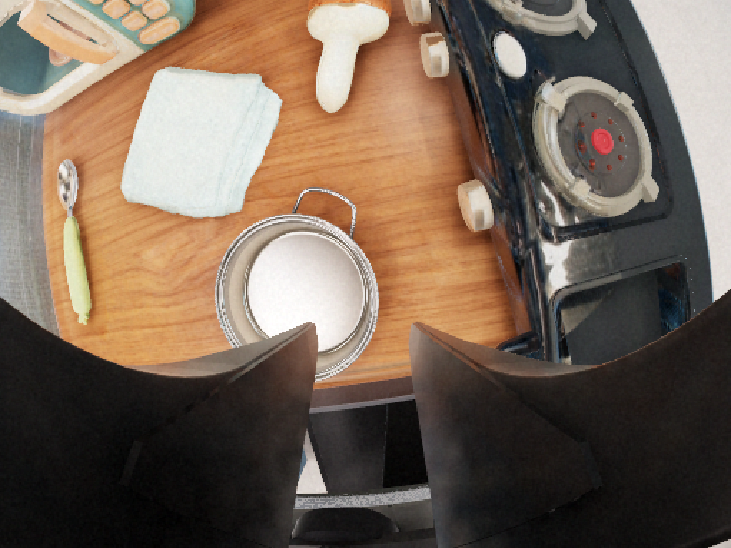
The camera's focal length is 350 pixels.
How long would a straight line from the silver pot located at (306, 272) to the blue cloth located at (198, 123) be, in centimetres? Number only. 13.5
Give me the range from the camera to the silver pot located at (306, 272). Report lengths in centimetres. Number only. 21.9
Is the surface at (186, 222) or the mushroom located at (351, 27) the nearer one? mushroom located at (351, 27)
